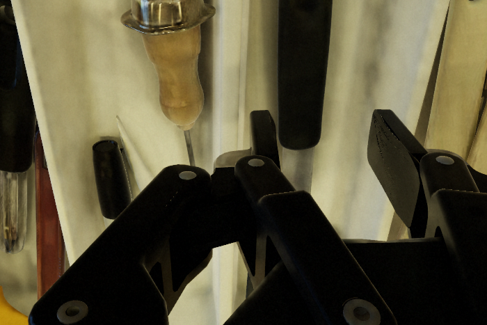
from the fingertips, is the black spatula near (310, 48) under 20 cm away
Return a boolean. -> true
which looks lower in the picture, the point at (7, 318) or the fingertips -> the point at (7, 318)
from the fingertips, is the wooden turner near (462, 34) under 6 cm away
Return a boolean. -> false
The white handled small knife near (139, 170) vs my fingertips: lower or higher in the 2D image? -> lower
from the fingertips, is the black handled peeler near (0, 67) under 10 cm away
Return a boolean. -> false
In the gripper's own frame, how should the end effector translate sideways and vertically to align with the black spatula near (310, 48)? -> right: 0.9 cm, up: 1.4 cm
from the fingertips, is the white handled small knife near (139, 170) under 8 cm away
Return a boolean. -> false
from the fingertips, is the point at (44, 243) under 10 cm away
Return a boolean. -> false
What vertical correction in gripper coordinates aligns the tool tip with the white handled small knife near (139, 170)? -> down: 7.1 cm
